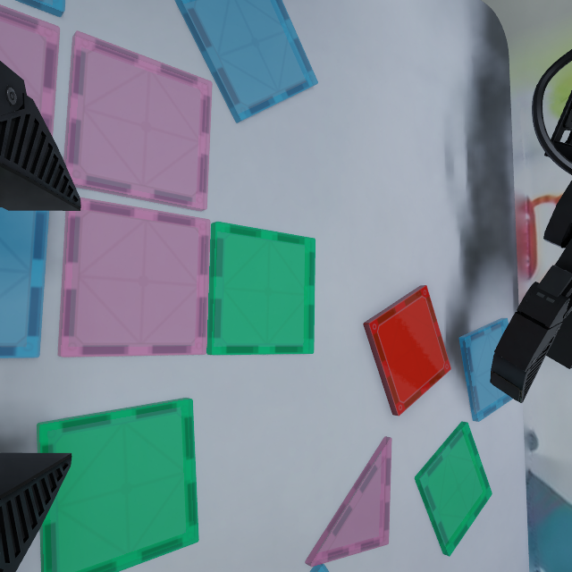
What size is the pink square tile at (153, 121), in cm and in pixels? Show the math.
True span: about 7.6 cm
Edges: (67, 115), (210, 126)
Span in the image = sqrt((210 - 67)^2 + (126 - 115)^2) = 143 px
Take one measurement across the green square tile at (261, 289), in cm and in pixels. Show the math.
True span: about 7.5 cm
Edges: (260, 354), (262, 228)
Span in the image = sqrt((262 - 260)^2 + (354 - 228)^2) = 126 px
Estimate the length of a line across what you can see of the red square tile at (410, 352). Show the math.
True span: about 7.6 cm
Edges: (394, 302), (423, 393)
Span in the image = sqrt((423 - 394)^2 + (393 - 302)^2) = 96 px
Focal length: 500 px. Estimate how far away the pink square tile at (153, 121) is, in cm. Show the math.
Distance = focal length * true span / span in the image = 500 * 7.6 / 143 = 26.6 cm
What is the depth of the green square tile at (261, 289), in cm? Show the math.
Distance = focal length * true span / span in the image = 500 * 7.5 / 126 = 29.8 cm
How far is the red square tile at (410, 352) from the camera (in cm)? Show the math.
Distance = focal length * true span / span in the image = 500 * 7.6 / 96 = 39.6 cm
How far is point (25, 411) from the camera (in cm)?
22.1
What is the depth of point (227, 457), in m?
0.28
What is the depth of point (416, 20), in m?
0.42
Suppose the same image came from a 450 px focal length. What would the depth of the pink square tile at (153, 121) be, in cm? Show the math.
Distance = focal length * true span / span in the image = 450 * 7.6 / 143 = 23.9 cm
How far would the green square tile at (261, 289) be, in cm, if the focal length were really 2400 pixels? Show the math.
Distance = focal length * true span / span in the image = 2400 * 7.5 / 126 = 142.9 cm
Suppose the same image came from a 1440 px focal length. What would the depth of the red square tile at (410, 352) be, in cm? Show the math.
Distance = focal length * true span / span in the image = 1440 * 7.6 / 96 = 114.0 cm
